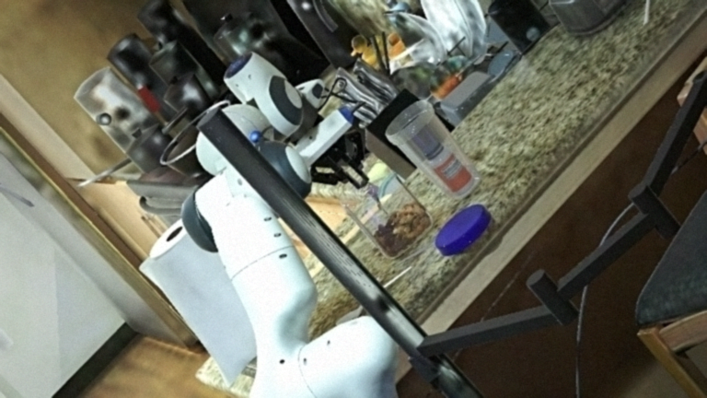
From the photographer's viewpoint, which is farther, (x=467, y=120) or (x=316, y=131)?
(x=467, y=120)

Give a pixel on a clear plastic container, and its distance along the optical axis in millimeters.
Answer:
[422,141], 3418 millimeters

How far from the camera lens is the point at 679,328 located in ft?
11.24

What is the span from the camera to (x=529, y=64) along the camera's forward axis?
3826 mm

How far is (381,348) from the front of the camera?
2.69 metres

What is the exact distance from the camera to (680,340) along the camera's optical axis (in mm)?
3449

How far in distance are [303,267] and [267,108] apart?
51.8 centimetres

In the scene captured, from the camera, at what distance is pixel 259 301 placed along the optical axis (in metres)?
2.75

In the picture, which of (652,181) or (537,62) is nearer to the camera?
(652,181)

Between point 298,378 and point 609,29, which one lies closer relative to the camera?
point 298,378

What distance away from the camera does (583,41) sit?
3705mm

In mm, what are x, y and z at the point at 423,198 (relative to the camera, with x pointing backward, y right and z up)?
(-3634, 138, 1)

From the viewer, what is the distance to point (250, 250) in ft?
9.03

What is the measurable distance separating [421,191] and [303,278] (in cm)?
95.2

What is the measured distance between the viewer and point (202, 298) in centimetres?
353.4

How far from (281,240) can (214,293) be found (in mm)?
787

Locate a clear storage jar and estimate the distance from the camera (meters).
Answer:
(404,219), 3.451 meters

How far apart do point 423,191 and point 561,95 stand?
33.7 cm

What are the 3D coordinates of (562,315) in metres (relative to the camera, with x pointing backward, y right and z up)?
(-2.275, 0.257, -0.143)
